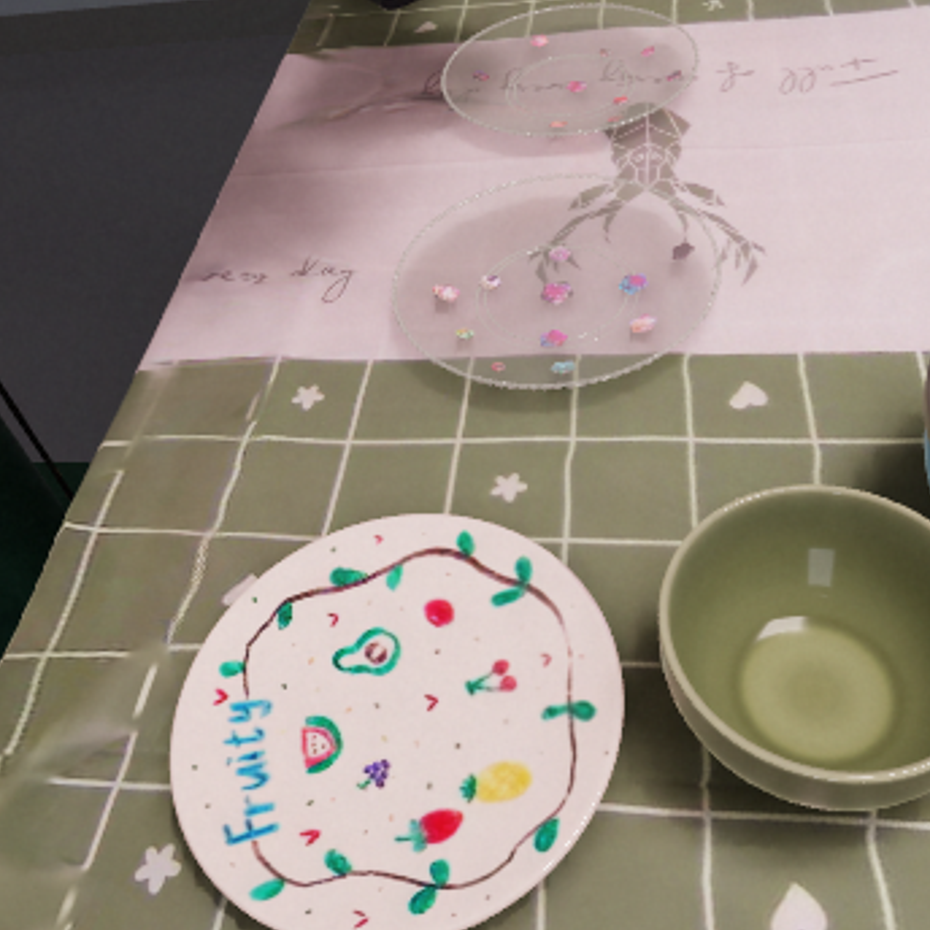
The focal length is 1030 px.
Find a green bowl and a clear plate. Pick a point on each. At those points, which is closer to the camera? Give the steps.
Green bowl: pixel (788, 636), depth ≈ 32.7 cm
Clear plate: pixel (582, 271), depth ≈ 47.3 cm
Comparison: 32.7 < 47.3
Closer to the camera: green bowl
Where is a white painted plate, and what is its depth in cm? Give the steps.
Position in the image: (417, 798)
Edges: (229, 898), (563, 565)
Apparent span = √((563 − 229)² + (898 − 565)²) = 472 px
Real span ≈ 14.0 cm
Depth = focal length × real span / apparent span = 1030 × 14.0 / 472 = 30.6 cm
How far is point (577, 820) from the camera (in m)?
0.290
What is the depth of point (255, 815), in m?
0.308
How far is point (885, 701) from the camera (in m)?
0.307
